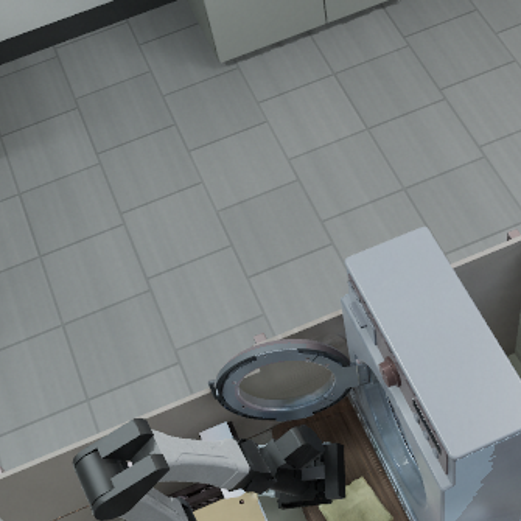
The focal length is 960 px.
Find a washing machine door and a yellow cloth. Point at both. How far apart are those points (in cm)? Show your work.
Washing machine door: pixel (283, 372), depth ≈ 166.1 cm
Yellow cloth: pixel (361, 520), depth ≈ 178.2 cm
Offset across the image ≈ 30.6 cm
Depth offset = 178.2 - 166.1 = 12.1 cm
Total distance = √(offset across the image² + depth offset²) = √(30.6² + 12.1²) = 32.9 cm
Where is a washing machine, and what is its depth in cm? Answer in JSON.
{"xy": [428, 319], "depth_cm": 142.3}
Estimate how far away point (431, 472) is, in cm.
141.3
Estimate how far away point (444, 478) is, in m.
1.402
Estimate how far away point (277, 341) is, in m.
1.602
